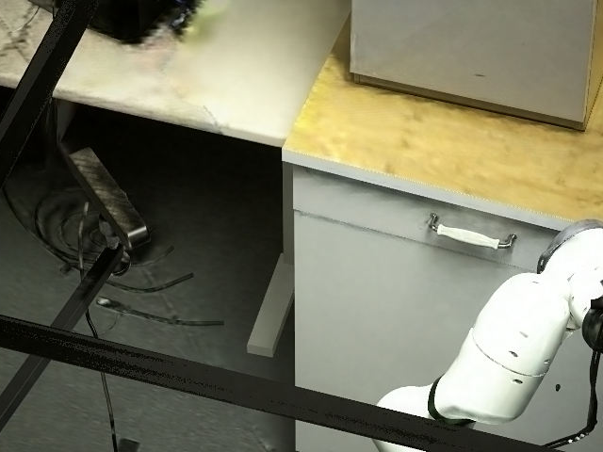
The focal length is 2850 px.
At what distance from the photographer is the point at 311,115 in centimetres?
451.6

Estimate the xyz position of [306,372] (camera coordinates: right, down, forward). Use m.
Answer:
(0.009, 0.251, 4.887)

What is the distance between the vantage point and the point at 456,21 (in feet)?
14.32

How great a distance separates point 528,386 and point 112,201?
1.911ft

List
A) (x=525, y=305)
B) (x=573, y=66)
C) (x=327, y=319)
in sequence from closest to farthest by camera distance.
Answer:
(x=525, y=305)
(x=573, y=66)
(x=327, y=319)

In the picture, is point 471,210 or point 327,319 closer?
point 471,210

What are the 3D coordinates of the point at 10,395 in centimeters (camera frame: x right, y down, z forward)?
(-35.9, 21.0, 352.3)

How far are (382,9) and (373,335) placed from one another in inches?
24.78

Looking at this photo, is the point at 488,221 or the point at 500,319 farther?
the point at 488,221

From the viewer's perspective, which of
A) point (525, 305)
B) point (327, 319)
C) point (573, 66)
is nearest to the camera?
point (525, 305)

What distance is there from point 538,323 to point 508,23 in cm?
84.7

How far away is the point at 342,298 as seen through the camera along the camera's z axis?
4714mm

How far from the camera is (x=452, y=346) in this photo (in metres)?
4.70

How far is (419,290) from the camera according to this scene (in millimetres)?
4632

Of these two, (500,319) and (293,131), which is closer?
(500,319)

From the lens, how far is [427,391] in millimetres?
3735

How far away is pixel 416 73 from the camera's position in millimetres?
4472

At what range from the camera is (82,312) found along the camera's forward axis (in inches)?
144.28

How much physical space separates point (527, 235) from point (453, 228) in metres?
0.12

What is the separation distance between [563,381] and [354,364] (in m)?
0.38

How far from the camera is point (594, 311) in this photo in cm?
358.0

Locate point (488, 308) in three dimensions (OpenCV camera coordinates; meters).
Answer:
(0.240, 0.106, 3.651)

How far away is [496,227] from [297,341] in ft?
1.73
